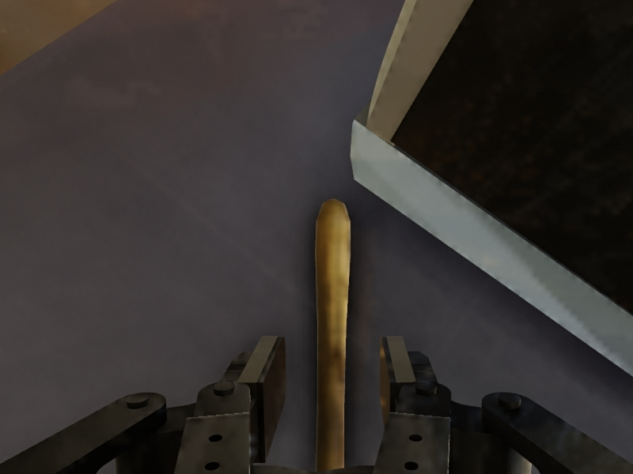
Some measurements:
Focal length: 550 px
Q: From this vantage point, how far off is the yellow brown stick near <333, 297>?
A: Somewhere near 0.196 metres.
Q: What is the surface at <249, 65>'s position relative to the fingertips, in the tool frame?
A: The move is 0.039 metres to the left, 0.104 metres up and 0.091 metres forward.
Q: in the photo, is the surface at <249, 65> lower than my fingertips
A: No.
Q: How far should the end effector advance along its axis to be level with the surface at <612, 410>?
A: 0.041 metres along the approach axis.
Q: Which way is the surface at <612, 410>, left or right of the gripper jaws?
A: Pretty sure it's right.
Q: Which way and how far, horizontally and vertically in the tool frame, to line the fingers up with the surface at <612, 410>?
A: The in-plane displacement from the gripper axis to the surface at <612, 410> amounts to 0.108 metres to the right and 0.033 metres down.
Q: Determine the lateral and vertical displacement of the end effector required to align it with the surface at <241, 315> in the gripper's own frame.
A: It needs 0.034 metres to the left and 0.009 metres up.
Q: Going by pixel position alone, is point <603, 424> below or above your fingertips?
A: In the photo, point <603, 424> is below the fingertips.
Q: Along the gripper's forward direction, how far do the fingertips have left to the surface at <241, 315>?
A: Close to 0.030 metres.
